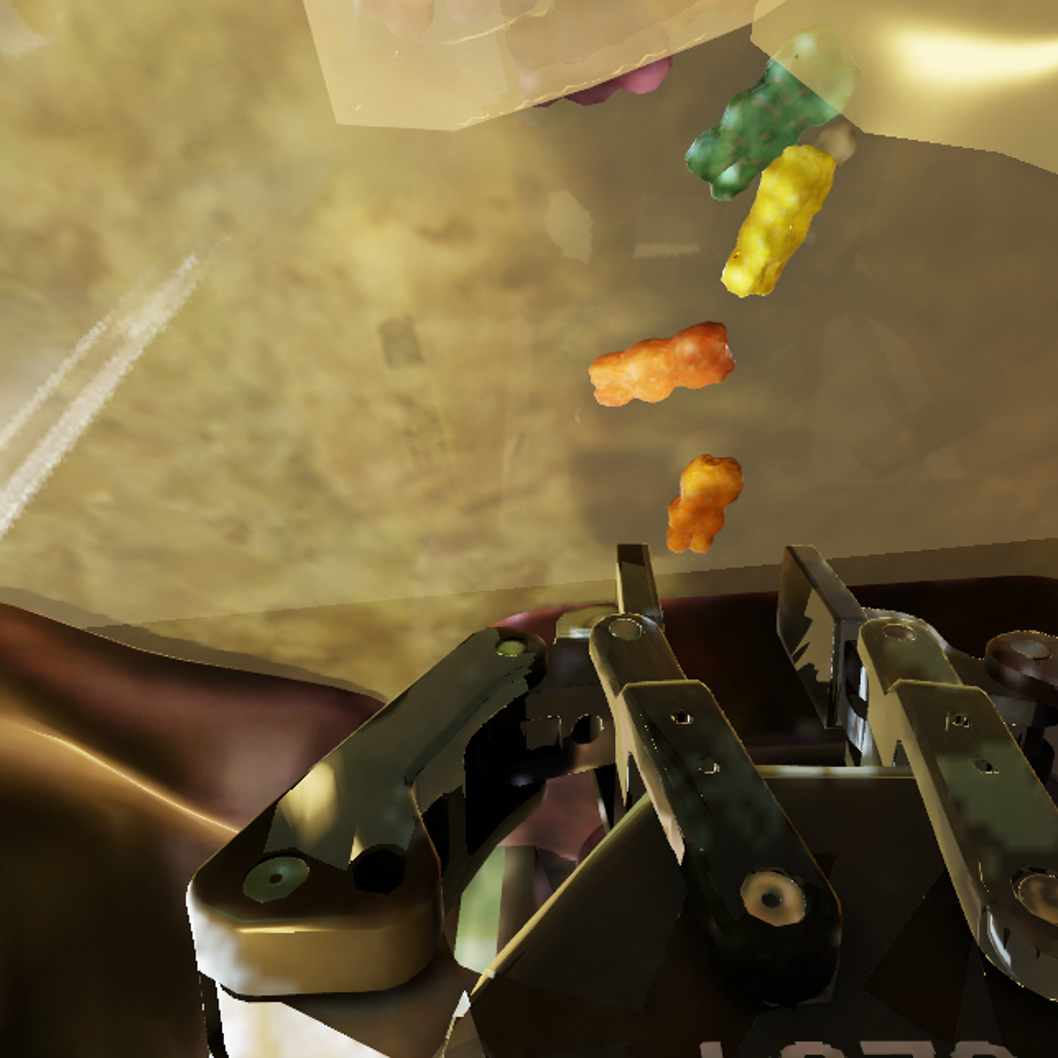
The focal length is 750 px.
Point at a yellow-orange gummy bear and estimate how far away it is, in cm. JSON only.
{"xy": [708, 479], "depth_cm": 17.1}
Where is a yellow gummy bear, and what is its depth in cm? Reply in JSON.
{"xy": [775, 241], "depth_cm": 13.0}
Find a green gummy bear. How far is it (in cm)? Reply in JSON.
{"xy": [764, 124], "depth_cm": 12.0}
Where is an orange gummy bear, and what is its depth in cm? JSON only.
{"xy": [634, 377], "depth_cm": 15.2}
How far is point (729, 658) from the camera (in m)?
0.196
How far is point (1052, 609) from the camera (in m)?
0.198
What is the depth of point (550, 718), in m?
0.117
